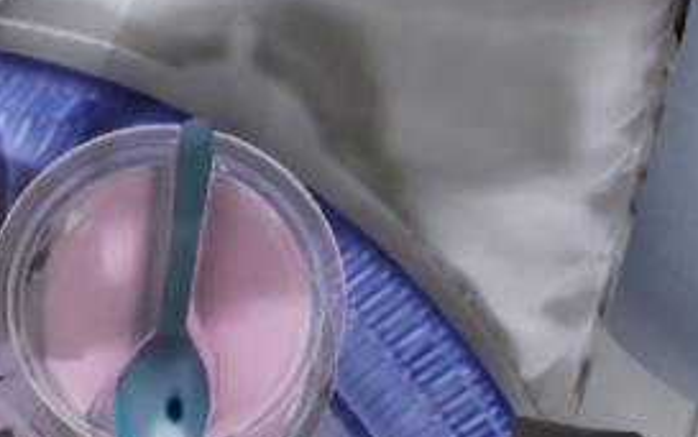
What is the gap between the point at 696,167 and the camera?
0.592 metres

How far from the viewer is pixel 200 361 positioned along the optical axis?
252 mm

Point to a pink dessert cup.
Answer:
(190, 343)

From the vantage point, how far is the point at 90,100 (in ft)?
1.104

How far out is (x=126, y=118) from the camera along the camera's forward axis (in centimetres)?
33.8

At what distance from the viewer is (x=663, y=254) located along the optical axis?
0.616m

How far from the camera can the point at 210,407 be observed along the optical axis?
0.251 m
